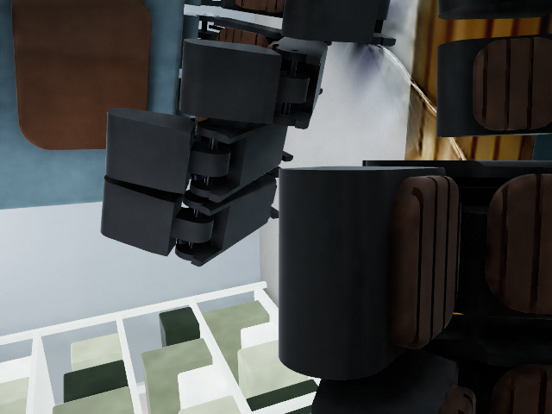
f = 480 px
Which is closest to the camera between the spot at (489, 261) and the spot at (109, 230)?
spot at (489, 261)
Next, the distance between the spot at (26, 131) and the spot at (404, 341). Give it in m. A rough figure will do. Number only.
0.16
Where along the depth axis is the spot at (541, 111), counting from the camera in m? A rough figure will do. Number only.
0.09
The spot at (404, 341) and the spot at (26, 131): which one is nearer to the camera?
spot at (404, 341)
